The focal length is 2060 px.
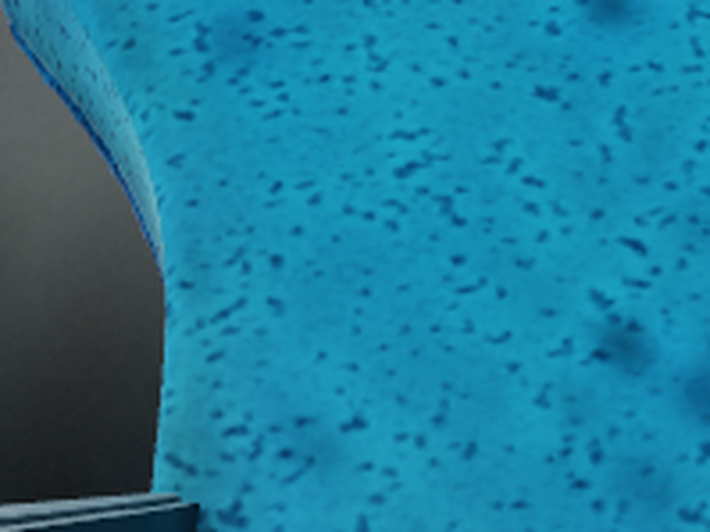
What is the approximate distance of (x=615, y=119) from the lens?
4.96 inches

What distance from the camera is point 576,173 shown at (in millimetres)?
124

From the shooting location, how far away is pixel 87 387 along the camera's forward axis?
161 mm

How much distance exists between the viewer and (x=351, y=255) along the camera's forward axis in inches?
4.77

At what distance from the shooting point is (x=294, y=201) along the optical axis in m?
0.12

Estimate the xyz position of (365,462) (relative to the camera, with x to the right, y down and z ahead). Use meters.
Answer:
(0.001, 0.011, 0.114)

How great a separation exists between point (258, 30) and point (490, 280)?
23 mm

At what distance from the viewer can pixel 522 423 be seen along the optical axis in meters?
0.12

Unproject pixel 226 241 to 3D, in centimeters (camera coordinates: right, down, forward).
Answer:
(-0.7, -0.1, 12.2)

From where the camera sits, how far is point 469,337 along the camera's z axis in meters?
0.12

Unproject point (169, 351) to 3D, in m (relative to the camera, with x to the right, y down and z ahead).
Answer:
(-0.010, 0.005, 0.119)

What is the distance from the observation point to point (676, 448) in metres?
0.11

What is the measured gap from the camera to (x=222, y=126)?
12.7cm
